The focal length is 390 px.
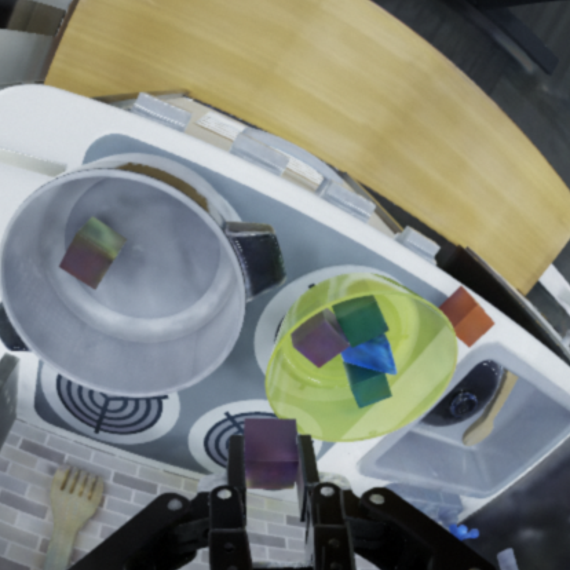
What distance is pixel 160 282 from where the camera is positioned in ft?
0.75

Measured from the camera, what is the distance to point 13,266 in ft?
0.53

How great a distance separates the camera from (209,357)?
19.8 centimetres

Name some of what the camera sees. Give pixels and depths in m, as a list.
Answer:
- grey pot (127,343): 0.229 m
- wooden utensil (75,488): 0.255 m
- orange cube (471,315): 0.232 m

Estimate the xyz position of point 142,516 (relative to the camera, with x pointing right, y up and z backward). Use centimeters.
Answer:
(-4.6, -7.5, -10.5)

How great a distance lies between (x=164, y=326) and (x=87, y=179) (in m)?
0.10

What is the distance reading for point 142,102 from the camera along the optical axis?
0.744 ft

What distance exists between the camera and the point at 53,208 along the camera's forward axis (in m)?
0.19

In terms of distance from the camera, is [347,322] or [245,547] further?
[347,322]

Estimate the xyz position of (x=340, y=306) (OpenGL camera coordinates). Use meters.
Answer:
(0.033, -0.012, -0.226)

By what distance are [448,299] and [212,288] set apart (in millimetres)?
158

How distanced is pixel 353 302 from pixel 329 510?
0.423ft

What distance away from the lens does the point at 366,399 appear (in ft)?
0.84

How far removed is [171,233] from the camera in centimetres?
21.3

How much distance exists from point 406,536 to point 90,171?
0.576 feet

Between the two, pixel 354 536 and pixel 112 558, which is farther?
pixel 354 536

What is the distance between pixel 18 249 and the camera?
164 mm

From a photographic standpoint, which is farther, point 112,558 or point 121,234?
point 121,234
